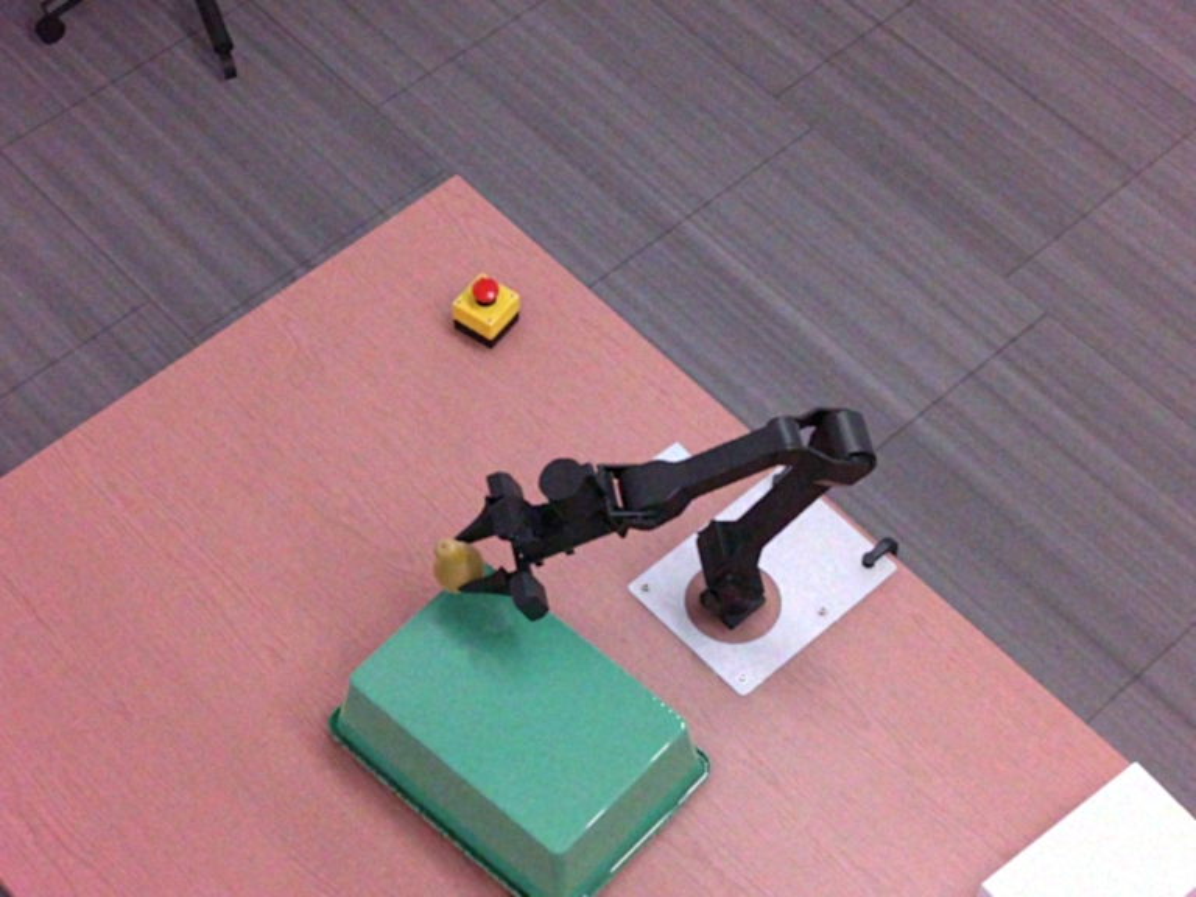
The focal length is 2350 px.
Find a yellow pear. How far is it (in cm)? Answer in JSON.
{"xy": [464, 564], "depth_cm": 285.1}
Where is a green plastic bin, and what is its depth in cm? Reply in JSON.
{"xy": [444, 737], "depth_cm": 282.2}
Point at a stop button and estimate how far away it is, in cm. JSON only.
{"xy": [489, 315], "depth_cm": 326.8}
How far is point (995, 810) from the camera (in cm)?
292.1
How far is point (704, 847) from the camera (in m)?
2.89
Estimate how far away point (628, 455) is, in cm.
321.1
